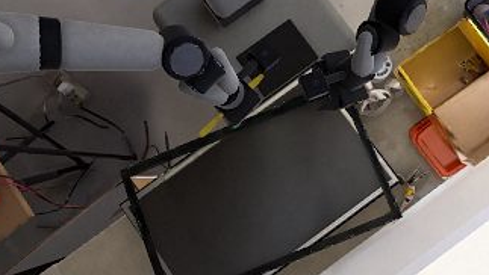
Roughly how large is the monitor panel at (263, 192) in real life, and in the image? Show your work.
Physical size ≈ 45.6 cm
Endpoints: (153, 238), (366, 151)
Size in the image = √((366 − 153)² + (238 − 151)²) = 230 px
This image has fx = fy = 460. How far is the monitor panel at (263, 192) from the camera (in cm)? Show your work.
Distance = focal length × physical size ÷ size in the image = 460 × 45.6 ÷ 230 = 91.2 cm
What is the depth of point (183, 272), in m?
0.891
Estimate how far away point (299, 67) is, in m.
1.339
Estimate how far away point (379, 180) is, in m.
0.892
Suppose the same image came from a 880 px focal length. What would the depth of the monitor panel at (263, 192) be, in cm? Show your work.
Distance = focal length × physical size ÷ size in the image = 880 × 45.6 ÷ 230 = 174.5 cm
